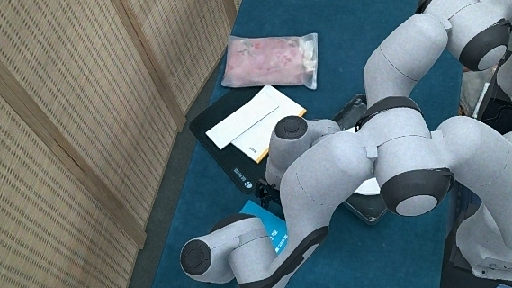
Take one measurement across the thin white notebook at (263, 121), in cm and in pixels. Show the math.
True span ≈ 21.1 cm
Opposite edges: (238, 149), (286, 97)
Span in pixels = √((286 - 238)² + (149 - 97)²) = 71 px
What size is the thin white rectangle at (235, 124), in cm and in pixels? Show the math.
True span ≈ 21.0 cm
Opposite edges: (213, 141), (271, 98)
Span in pixels = √((271 - 213)² + (141 - 98)²) = 72 px
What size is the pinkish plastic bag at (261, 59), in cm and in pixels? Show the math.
True span ≈ 27.4 cm
Opposite edges: (226, 58), (317, 61)
Span in pixels = √((317 - 226)² + (61 - 58)²) = 91 px
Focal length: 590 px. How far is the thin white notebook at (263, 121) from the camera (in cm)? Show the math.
Distance from the camera = focal length × true span / span in pixels = 590 × 21.1 / 71 = 175.3 cm
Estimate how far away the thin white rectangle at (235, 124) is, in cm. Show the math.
Distance from the camera = focal length × true span / span in pixels = 590 × 21.0 / 72 = 172.1 cm
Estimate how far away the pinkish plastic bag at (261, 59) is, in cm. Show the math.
Distance from the camera = focal length × true span / span in pixels = 590 × 27.4 / 91 = 177.6 cm
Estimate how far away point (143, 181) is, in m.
2.205
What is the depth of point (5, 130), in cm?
135.5
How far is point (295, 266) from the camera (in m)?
1.104
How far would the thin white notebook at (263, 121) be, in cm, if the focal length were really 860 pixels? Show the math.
Distance from the camera = focal length × true span / span in pixels = 860 × 21.1 / 71 = 255.6 cm
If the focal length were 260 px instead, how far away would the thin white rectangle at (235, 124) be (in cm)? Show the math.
Distance from the camera = focal length × true span / span in pixels = 260 × 21.0 / 72 = 75.8 cm
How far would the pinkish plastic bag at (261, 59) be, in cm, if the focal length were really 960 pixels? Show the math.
Distance from the camera = focal length × true span / span in pixels = 960 × 27.4 / 91 = 289.1 cm
